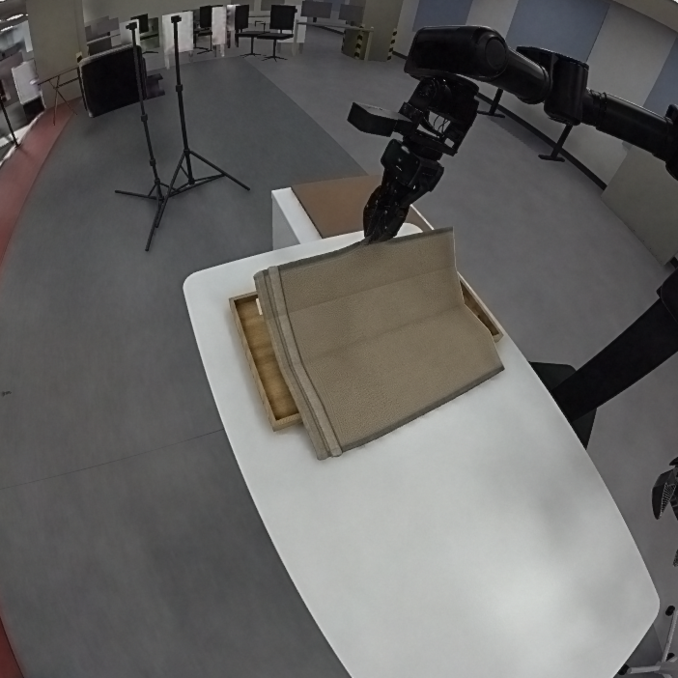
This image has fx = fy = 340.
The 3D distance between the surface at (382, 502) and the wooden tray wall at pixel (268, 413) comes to 8.7 inches.
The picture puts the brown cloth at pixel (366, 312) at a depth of 23.8 inches.
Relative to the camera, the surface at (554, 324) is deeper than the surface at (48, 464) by 31.0 inches.
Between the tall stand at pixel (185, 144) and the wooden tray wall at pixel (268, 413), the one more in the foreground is the wooden tray wall.
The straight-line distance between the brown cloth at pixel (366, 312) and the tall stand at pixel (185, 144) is 73.1 inches.
